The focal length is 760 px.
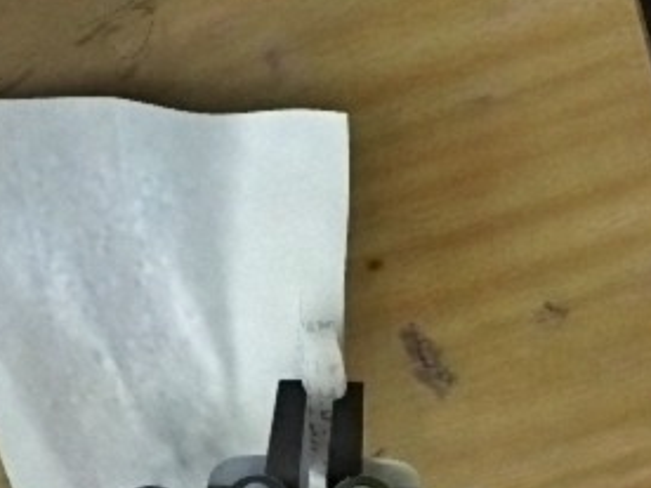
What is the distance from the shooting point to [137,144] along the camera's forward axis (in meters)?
0.184

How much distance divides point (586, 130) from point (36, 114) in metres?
0.145

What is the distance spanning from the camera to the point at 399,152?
0.197 meters

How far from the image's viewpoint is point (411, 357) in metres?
0.220

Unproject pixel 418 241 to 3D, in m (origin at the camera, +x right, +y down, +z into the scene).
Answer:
(0.025, -0.001, 0.206)

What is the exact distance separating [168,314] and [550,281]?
106mm

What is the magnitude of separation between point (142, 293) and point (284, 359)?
47 mm

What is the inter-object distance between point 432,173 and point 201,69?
0.216ft

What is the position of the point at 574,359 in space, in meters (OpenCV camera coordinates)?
(0.075, 0.034, 0.218)

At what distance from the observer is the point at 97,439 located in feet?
0.761

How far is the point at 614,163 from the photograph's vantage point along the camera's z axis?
0.637 ft

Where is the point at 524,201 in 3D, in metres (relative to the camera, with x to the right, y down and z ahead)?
(0.054, -0.012, 0.200)

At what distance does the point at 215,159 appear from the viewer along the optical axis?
174 mm

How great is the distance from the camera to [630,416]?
0.225 metres

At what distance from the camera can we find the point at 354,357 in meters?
0.221

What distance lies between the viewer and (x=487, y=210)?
0.202 meters
